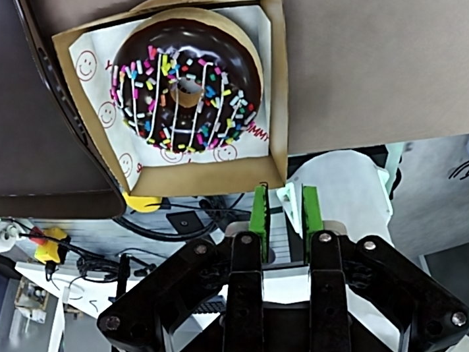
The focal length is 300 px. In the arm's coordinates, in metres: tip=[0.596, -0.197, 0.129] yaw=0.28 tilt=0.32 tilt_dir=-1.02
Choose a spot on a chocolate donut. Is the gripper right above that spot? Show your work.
Chocolate donut: at (218, 57)
Spot straight below the gripper: (276, 132)
Gap right in the picture ≈ -0.030 m
Gap up in the picture ≈ 0.071 m
Picture right, in the arm's axes = (cos(yaw), sin(yaw)) = (cos(0.28), sin(0.28)) = (0.961, 0.276)
Picture up, in the arm's axes = (-sin(yaw), cos(yaw)) = (-0.276, 0.961)
Move = gap right · picture right + gap up · picture up = -0.030 · (0.961, 0.276) + 0.071 · (-0.276, 0.961) = (-0.048, 0.060) m
New position = tip + move = (0.596, -0.197) + (-0.048, 0.060) = (0.548, -0.137) m
Distance to move = √((-0.048)² + 0.060²) = 0.077 m
Lined up (within 0.02 m)? 0.077 ≥ 0.02, so no
